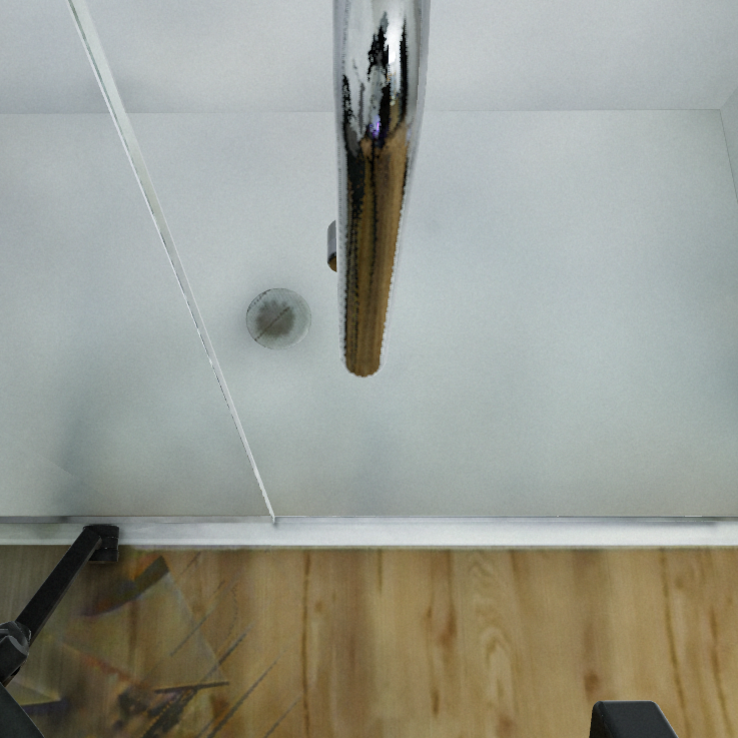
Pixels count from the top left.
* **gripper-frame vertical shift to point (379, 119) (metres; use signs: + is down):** -0.079
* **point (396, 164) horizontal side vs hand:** right
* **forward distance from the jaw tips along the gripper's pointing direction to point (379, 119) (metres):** 0.068
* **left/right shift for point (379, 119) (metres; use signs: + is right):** 0.023
